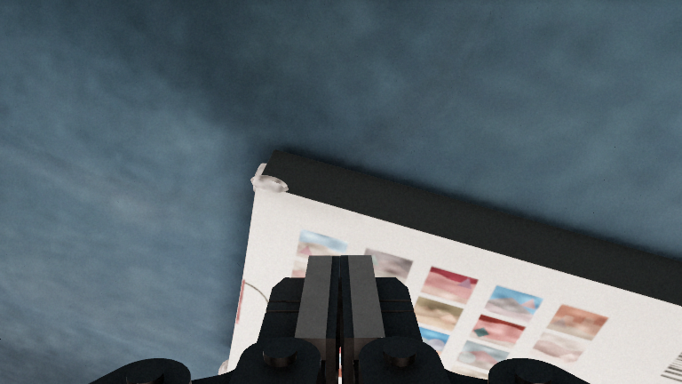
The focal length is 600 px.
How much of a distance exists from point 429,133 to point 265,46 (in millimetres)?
50

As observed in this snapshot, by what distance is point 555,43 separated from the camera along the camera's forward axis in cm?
14.4

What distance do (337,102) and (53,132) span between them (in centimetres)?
9.0

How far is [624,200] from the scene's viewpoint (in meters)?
0.17

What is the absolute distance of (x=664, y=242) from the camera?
173mm

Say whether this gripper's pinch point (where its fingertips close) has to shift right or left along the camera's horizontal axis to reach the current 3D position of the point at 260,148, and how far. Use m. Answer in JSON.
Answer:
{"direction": "left", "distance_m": 0.023}

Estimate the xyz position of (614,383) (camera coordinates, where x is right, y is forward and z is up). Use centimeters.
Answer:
(8.3, 18.3, -5.8)

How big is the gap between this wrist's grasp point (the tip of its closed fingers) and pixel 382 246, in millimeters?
41

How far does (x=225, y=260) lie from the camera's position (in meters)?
0.21

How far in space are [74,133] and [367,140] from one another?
90 mm

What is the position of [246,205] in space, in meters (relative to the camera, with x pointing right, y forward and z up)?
(-0.030, 0.190, -0.004)

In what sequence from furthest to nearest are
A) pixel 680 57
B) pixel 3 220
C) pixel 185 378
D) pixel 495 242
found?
pixel 3 220 > pixel 495 242 > pixel 680 57 > pixel 185 378

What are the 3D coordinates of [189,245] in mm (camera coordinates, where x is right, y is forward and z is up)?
(-51, 205, -18)

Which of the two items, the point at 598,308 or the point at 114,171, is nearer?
the point at 598,308

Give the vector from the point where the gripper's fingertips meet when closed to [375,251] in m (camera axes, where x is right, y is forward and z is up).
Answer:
(0.010, 0.040, 0.009)

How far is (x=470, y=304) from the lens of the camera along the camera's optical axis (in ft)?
0.57

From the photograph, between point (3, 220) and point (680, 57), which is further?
point (3, 220)

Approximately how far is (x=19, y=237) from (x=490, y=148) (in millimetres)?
167

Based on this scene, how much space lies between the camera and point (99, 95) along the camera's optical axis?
0.570ft

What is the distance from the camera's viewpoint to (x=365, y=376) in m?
0.08

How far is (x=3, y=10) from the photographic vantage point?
0.16 m

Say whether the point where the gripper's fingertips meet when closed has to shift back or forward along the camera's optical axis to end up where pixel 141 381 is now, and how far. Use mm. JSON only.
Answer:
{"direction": "back", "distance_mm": 47}

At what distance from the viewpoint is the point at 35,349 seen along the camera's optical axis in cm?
25.7

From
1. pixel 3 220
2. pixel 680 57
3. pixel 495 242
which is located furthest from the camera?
pixel 3 220

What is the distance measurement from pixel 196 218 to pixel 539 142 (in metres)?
0.11

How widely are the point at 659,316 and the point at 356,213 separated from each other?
0.09 meters

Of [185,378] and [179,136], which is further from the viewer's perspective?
[179,136]
